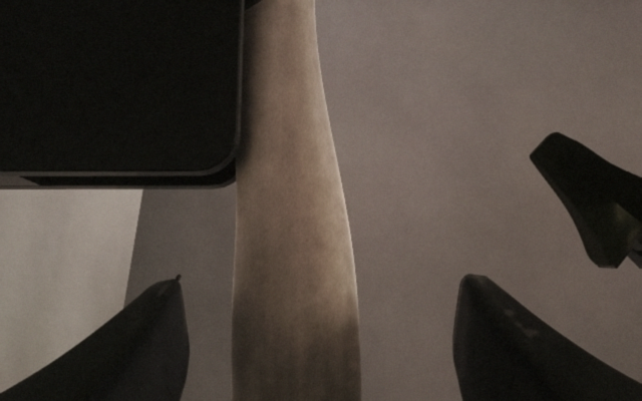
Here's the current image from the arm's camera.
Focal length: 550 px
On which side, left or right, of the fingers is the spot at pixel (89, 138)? left
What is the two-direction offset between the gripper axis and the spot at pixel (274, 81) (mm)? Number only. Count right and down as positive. (-11, -47)
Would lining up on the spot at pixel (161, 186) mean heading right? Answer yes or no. No
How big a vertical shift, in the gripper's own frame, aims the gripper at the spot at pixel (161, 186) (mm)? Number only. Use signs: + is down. -20
